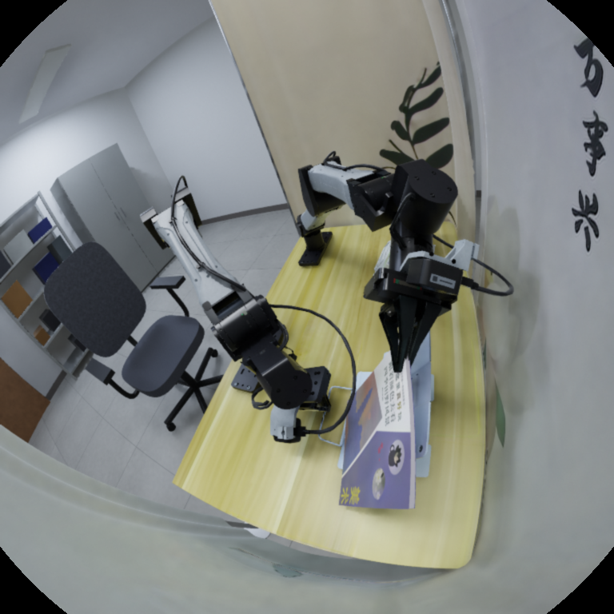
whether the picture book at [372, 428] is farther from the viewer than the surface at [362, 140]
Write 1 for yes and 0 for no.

0

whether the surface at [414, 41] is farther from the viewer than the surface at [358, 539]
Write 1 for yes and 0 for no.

1

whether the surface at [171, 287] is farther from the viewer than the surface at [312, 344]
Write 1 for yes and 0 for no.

1

